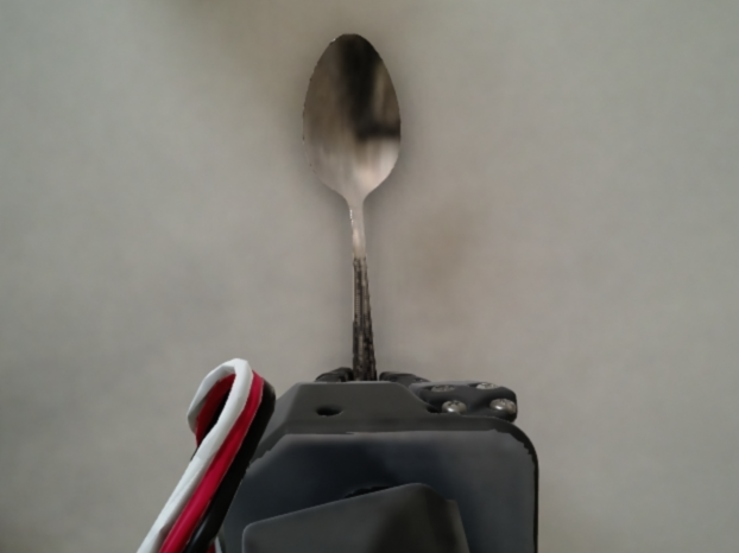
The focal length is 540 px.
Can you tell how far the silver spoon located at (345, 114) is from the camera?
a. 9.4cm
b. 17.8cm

b.

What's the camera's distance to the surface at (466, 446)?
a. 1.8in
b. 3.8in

b.

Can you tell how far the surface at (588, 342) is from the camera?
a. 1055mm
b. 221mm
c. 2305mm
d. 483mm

b.

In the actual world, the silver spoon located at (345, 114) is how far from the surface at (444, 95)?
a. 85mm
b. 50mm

b.

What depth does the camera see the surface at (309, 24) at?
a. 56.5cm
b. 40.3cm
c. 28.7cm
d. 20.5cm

d.

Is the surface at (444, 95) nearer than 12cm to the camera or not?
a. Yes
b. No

b.

